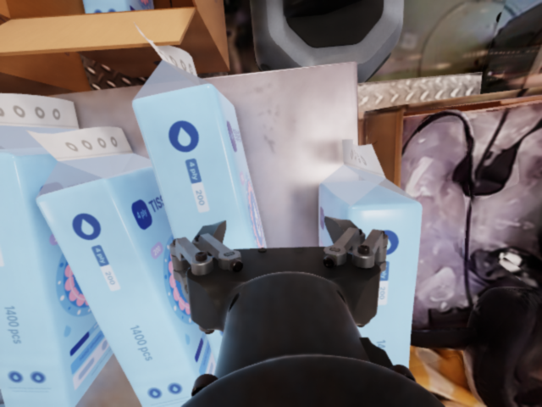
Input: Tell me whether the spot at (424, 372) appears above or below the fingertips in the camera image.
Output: Below
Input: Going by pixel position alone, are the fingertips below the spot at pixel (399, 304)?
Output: No
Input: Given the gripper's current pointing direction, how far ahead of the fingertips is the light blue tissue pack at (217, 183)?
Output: 3.6 centimeters
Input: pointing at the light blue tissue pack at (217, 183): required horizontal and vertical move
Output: 5.9 centimeters left, 2.7 centimeters up
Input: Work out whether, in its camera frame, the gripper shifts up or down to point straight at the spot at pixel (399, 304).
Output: Down
